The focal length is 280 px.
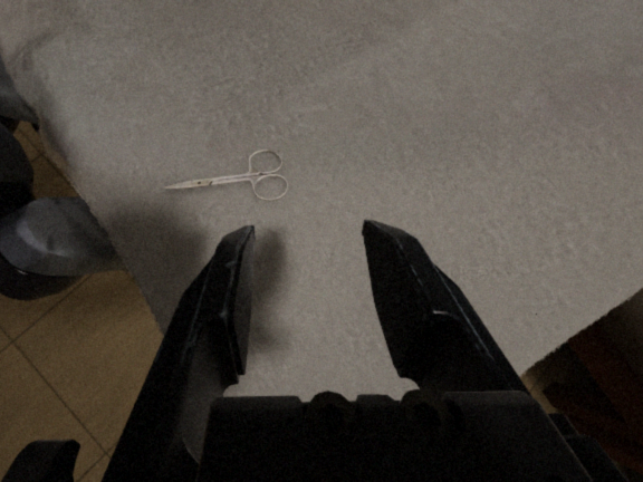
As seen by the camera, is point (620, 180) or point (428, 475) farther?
point (620, 180)

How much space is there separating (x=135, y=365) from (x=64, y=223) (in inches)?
30.75

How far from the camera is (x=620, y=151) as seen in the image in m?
0.205

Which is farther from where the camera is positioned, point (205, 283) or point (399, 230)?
point (399, 230)

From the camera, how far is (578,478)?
2.6cm

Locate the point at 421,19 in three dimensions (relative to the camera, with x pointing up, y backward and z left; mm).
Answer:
(183, -240, -79)

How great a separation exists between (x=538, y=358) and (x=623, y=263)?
0.079 m

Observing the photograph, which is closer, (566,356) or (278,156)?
(278,156)

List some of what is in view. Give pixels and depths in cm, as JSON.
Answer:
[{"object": "small silver scissors", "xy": [198, 183], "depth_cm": 17.7}]

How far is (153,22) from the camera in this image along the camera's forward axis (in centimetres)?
22.8

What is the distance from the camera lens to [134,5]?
233 mm

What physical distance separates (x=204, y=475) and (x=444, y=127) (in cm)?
23.3

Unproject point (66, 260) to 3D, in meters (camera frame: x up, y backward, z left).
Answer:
(-0.021, -0.260, 0.272)

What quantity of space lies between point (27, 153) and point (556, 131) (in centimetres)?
141.5

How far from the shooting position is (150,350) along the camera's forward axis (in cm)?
84.5

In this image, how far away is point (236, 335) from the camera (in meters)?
0.060

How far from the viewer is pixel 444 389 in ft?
0.212

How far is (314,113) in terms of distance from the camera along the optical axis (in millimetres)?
207
